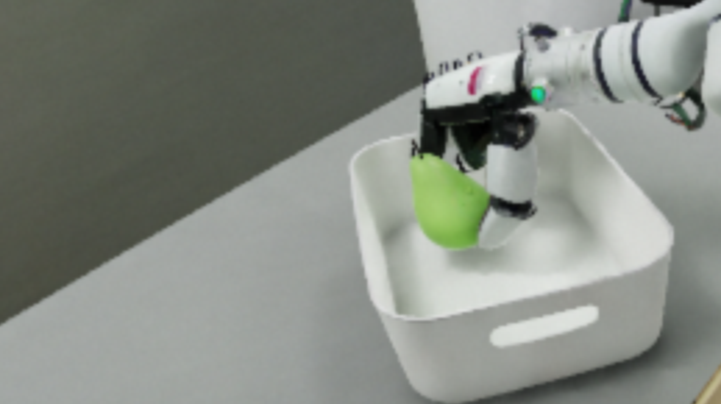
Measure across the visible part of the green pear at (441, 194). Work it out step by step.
True size ≈ 5.9 cm
Edge pixels: (420, 228), (458, 170)
Size in the image = sqrt((458 - 420)^2 + (228 - 170)^2) = 69 px
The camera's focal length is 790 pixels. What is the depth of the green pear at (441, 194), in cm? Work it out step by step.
Depth = focal length * true size / size in the image = 790 * 5.9 / 69 = 67.6 cm
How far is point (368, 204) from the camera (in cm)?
74.1
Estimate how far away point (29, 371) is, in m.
0.634
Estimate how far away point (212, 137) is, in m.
1.615
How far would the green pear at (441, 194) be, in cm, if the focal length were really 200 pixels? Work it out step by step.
Depth = focal length * true size / size in the image = 200 * 5.9 / 69 = 17.1 cm
